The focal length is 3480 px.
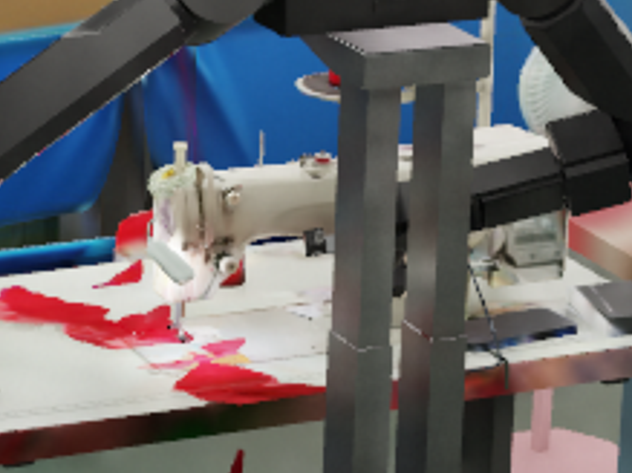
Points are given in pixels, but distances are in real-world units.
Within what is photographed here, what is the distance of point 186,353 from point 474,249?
40.5 centimetres

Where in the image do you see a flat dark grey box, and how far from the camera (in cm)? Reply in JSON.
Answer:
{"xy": [627, 298], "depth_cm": 449.9}

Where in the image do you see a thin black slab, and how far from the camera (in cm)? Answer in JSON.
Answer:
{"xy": [561, 327], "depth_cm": 442.6}

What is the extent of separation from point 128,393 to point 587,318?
2.142ft

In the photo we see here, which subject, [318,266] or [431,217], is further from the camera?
[318,266]

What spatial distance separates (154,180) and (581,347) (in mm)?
581

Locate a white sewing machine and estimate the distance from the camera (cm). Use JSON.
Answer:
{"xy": [203, 214], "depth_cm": 427.5}

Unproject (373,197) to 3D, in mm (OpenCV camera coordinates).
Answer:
(64, -43, 3863)

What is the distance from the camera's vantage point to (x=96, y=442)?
4102 mm

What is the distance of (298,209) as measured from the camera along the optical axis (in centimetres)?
432.7

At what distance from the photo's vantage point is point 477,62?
3.859 m

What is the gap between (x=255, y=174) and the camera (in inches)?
170.33

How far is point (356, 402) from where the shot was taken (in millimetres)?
3929

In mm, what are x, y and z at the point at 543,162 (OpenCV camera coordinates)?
(274, -88, 4213)

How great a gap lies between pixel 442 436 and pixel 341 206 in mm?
300

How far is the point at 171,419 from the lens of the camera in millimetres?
4138

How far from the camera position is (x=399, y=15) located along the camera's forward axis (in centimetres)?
391.2

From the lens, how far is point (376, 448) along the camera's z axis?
396.0 centimetres
